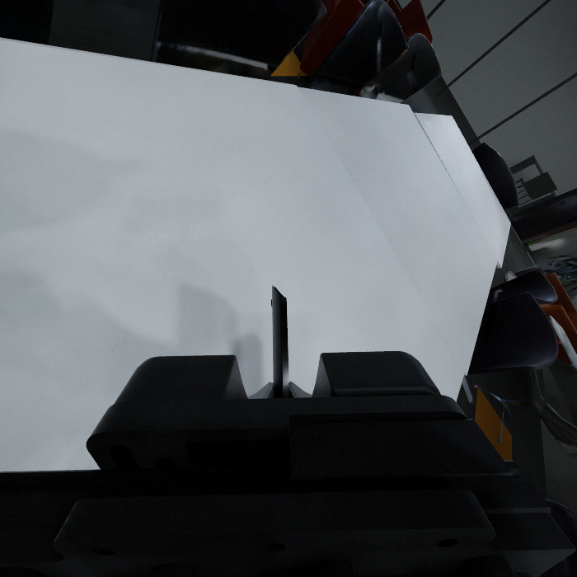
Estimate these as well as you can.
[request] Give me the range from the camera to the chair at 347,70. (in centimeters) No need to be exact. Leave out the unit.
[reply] 121
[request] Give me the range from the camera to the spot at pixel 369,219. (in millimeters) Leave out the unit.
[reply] 560
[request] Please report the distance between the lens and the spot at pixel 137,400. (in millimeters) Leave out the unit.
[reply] 42
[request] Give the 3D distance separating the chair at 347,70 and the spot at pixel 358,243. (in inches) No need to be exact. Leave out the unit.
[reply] 48
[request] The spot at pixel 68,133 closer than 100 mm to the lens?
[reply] no
